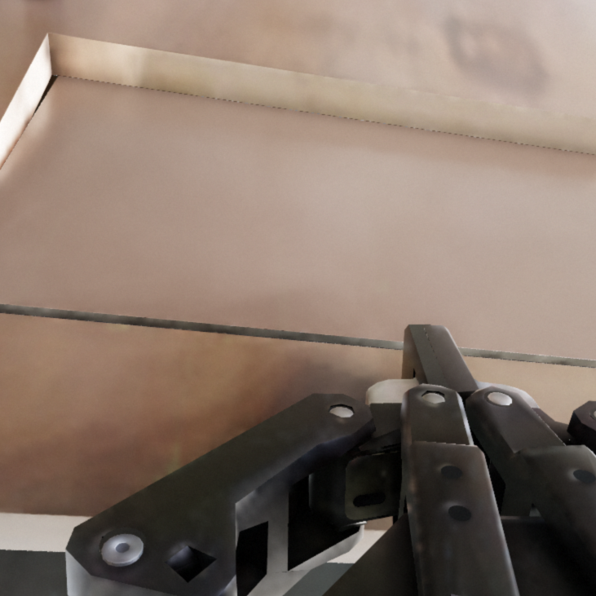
Taking depth into account, the spot at pixel 33,143 and the spot at pixel 209,431 are 6in apart.
Of the spot at pixel 68,228 and the spot at pixel 209,431, the lower depth value goes to the spot at pixel 209,431.
The spot at pixel 490,39 and the spot at pixel 251,195 sit about 8in from each other.
The estimated depth of the spot at pixel 251,195 from the camera is 9in.
The camera sees the spot at pixel 457,147 at a depth of 12in.
Between the spot at pixel 490,39 and the spot at pixel 168,443, the one lying at greater depth is the spot at pixel 490,39.
